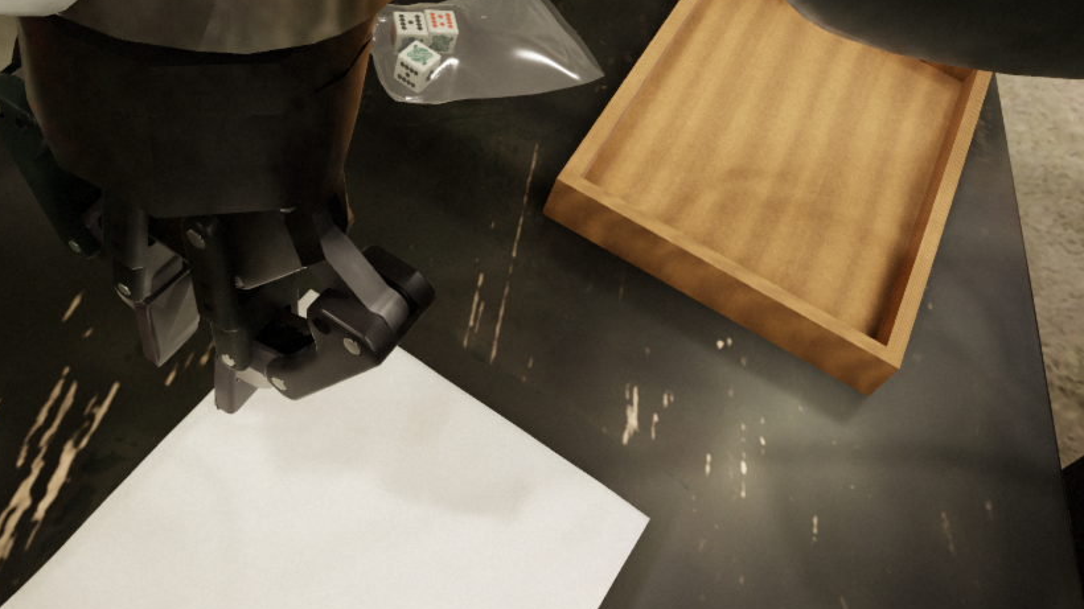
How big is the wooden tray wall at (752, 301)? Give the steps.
Real span ≈ 17.0 cm
Opposite edges: (551, 190), (888, 377)
Span in pixels = √((888 - 551)² + (377 - 190)²) = 385 px
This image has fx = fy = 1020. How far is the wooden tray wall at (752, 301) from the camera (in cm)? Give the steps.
Distance from the camera = focal length × real span / span in pixels = 1020 × 17.0 / 385 = 45.0 cm
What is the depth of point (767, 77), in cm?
55.8
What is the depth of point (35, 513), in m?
0.353
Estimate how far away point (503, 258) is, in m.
0.460
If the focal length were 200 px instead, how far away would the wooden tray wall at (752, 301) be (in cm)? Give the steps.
Distance from the camera = focal length × real span / span in pixels = 200 × 17.0 / 385 = 8.8 cm
